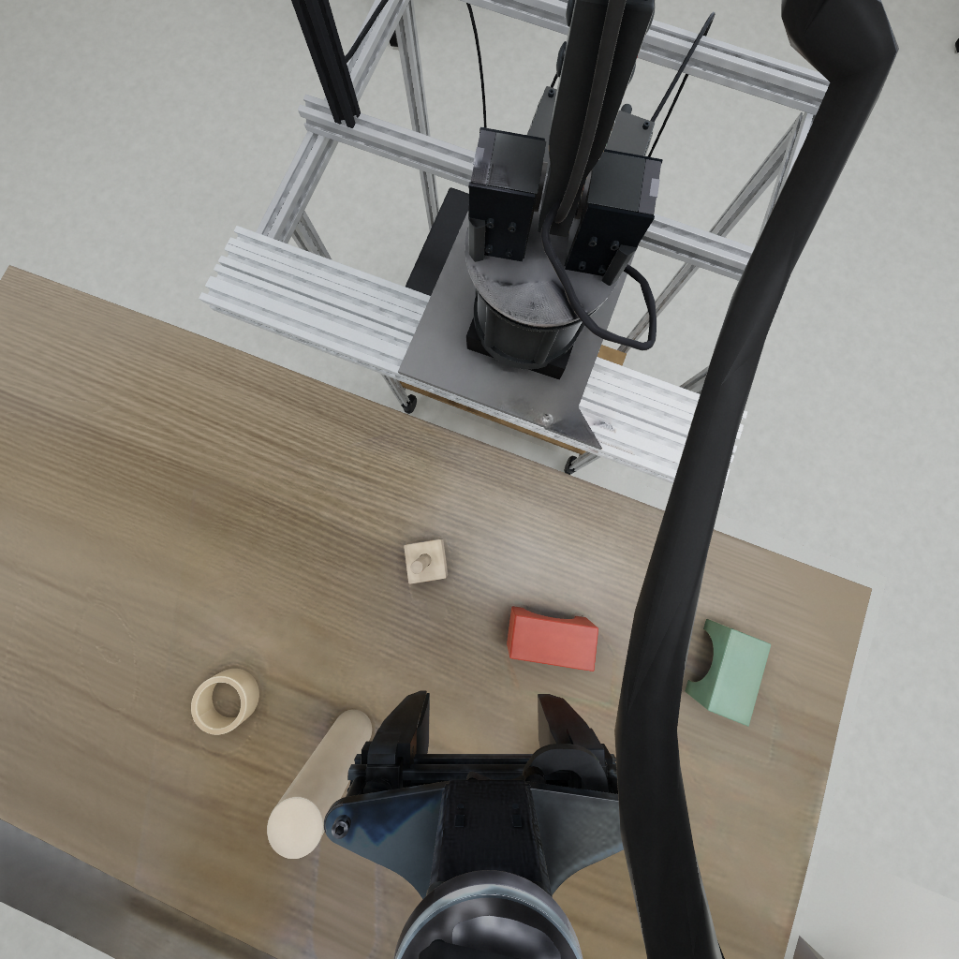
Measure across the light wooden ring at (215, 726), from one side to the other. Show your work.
Actual size ≈ 4.1 cm
Edge pixels: (209, 678), (240, 723)
Size in the image = sqrt((240 - 209)^2 + (723 - 678)^2) = 55 px
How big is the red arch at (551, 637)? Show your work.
Actual size ≈ 6.3 cm
Edge pixels: (508, 631), (596, 645)
Size in the image = sqrt((596 - 508)^2 + (645 - 631)^2) = 89 px
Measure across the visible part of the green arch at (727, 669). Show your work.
Actual size ≈ 5.9 cm
Edge pixels: (715, 713), (739, 631)
Size in the image = sqrt((739 - 715)^2 + (713 - 631)^2) = 85 px
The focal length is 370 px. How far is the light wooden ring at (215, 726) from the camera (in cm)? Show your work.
Depth = focal length * actual size / size in the image = 370 * 4.1 / 55 = 27.6 cm
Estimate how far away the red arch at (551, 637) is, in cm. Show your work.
Depth = focal length * actual size / size in the image = 370 * 6.3 / 89 = 26.2 cm
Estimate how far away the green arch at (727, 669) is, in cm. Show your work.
Depth = focal length * actual size / size in the image = 370 * 5.9 / 85 = 25.7 cm
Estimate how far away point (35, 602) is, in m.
0.297
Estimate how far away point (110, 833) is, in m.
0.275
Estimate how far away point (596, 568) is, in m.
0.300
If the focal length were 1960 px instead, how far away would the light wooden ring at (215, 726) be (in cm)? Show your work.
Depth = focal length * actual size / size in the image = 1960 * 4.1 / 55 = 146.1 cm
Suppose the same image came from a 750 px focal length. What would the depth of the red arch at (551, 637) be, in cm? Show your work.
Depth = focal length * actual size / size in the image = 750 * 6.3 / 89 = 53.1 cm
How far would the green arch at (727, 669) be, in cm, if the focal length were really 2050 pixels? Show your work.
Depth = focal length * actual size / size in the image = 2050 * 5.9 / 85 = 142.3 cm
